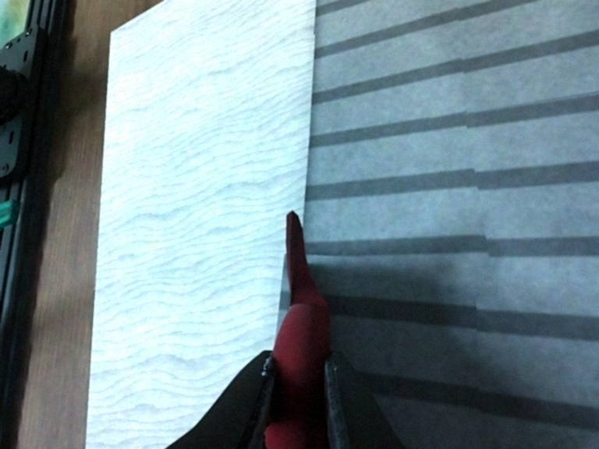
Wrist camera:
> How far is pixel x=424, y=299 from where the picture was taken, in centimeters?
14.8 cm
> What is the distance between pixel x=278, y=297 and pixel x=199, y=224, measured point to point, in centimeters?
6.3 cm
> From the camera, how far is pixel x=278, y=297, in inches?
7.2 in
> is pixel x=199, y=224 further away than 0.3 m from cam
no
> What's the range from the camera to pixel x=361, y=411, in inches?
2.6 in
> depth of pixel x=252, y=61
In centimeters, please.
23.3 cm
